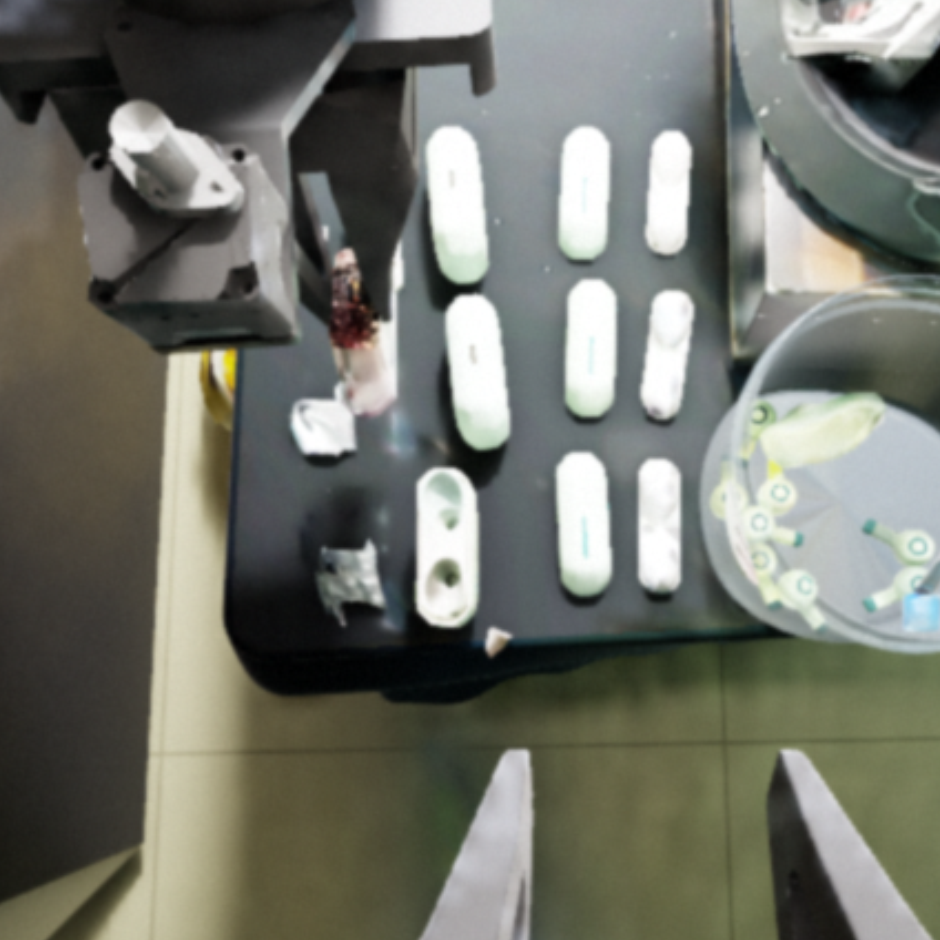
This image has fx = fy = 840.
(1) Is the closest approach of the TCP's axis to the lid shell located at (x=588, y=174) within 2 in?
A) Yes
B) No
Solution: A
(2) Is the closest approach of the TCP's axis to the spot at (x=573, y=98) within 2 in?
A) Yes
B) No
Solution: A
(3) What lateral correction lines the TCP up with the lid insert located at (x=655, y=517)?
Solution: right by 0.7 in
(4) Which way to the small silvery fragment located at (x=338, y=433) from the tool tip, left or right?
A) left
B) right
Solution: A
